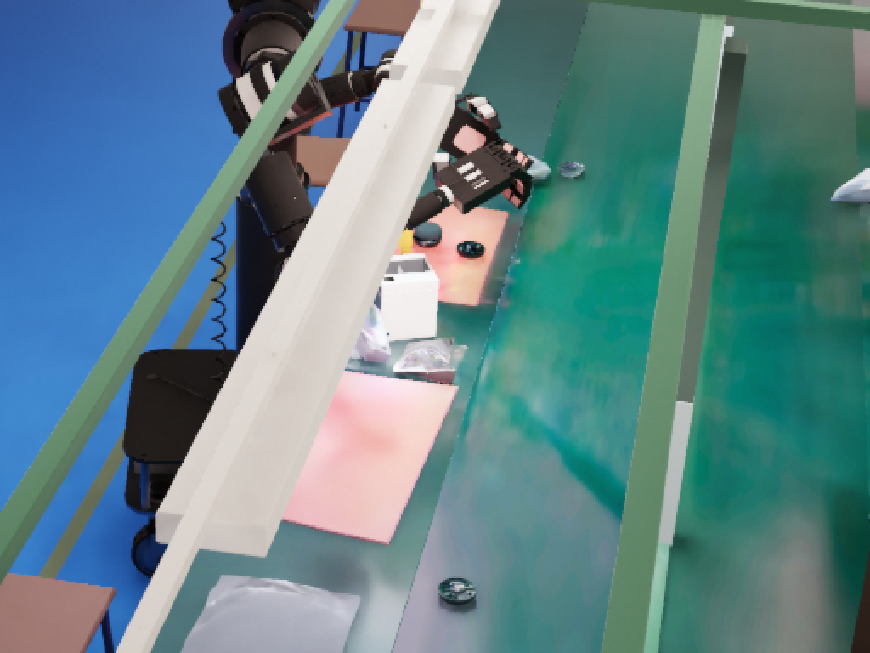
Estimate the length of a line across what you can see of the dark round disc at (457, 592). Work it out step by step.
Real size ≈ 6.6 cm
Opposite edges: (438, 592), (475, 592)
Size in the image = 475 - 438 = 37 px
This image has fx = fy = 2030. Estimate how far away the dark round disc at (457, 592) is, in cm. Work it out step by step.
Depth = focal length · real size / size in the image = 2030 · 6.6 / 37 = 362.1 cm
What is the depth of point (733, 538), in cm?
386.9
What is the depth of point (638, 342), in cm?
452.4
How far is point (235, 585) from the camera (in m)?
3.619
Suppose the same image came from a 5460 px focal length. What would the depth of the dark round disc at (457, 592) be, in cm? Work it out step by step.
Depth = focal length · real size / size in the image = 5460 · 6.6 / 37 = 973.9 cm
